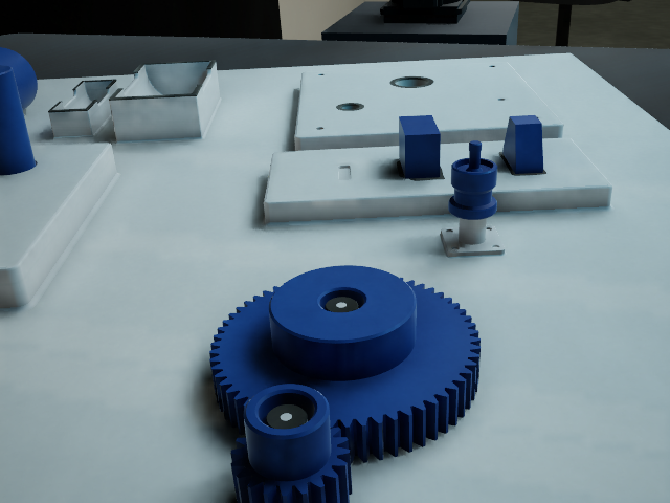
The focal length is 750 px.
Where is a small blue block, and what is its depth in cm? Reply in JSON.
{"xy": [523, 140], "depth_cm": 26.1}
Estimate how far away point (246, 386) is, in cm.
16.1
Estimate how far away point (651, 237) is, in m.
0.235
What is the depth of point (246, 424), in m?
0.134
